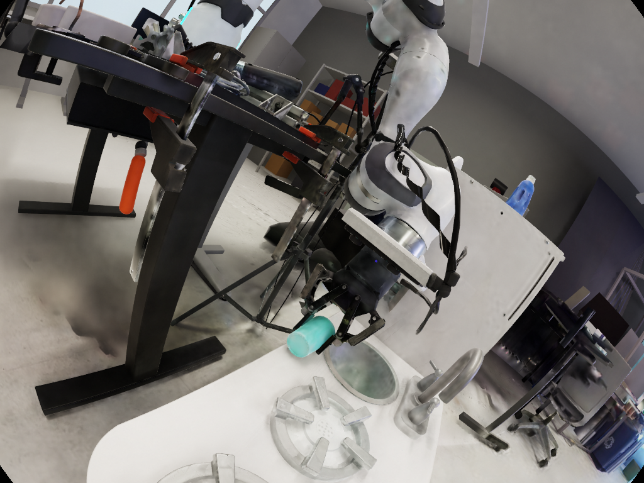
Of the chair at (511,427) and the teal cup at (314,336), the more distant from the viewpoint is the chair.
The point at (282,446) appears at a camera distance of 215 mm.
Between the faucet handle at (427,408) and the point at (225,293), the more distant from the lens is the point at (225,293).
